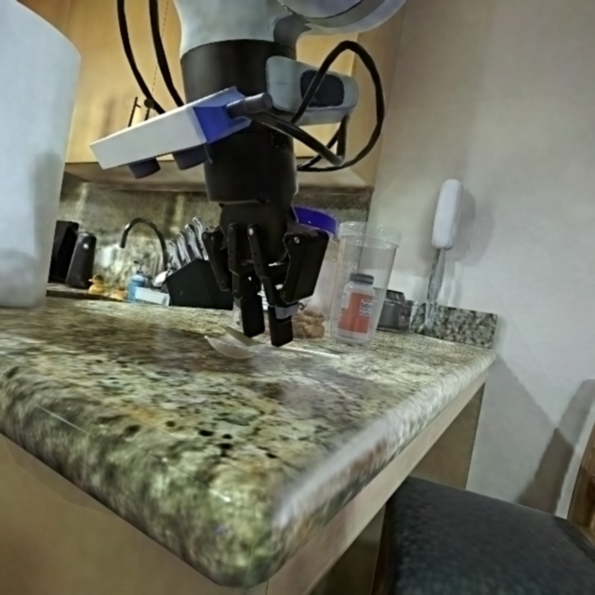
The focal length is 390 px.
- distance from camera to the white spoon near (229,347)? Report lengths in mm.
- 312mm
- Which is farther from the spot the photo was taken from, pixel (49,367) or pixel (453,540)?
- pixel (453,540)
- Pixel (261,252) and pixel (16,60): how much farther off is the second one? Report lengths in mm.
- 49mm
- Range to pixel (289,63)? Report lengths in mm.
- 270mm
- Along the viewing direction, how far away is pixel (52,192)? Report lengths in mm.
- 417mm
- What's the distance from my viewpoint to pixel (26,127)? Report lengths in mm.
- 377mm
